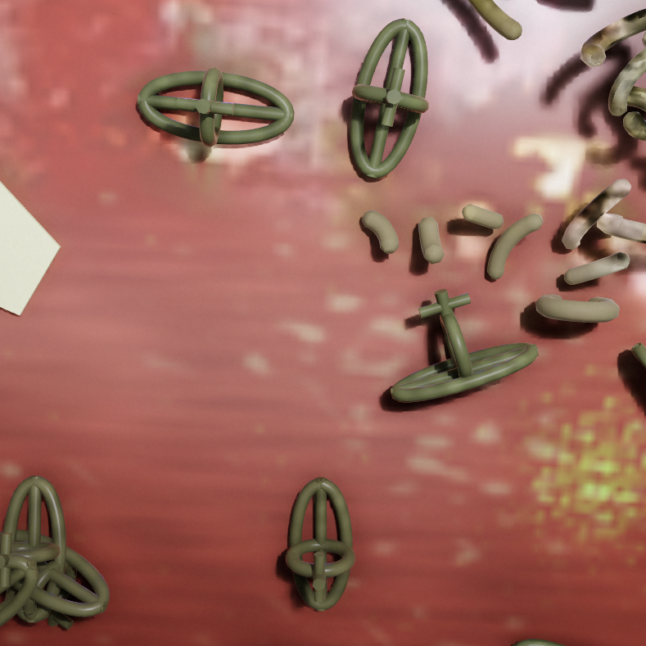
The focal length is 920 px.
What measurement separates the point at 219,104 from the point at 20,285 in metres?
0.058

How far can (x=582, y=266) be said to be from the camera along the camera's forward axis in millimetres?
179

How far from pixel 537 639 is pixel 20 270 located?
13.6 cm

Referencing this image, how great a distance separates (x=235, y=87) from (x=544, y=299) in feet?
0.237

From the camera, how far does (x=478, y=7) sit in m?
0.168

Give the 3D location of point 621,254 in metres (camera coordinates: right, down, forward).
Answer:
(0.056, -0.013, 0.172)

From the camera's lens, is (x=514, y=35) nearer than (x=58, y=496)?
Yes

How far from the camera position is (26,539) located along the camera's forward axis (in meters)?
0.196

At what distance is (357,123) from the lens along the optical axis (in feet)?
0.582

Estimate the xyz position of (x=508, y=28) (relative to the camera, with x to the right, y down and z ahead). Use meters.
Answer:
(0.033, -0.053, 0.165)

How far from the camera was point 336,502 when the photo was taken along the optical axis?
0.636 feet

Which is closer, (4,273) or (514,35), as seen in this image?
(514,35)

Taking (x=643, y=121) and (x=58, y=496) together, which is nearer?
(x=643, y=121)

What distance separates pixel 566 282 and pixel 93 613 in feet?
0.379

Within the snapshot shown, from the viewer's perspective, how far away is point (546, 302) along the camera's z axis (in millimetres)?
176

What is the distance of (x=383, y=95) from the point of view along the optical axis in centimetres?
16.5

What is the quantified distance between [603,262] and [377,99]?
0.173ft

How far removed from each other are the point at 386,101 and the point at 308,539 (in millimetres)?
93

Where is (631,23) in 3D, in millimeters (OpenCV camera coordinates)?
(55, -53, 162)

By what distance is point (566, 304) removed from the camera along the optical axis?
173 mm

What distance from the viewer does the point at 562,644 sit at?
0.662ft
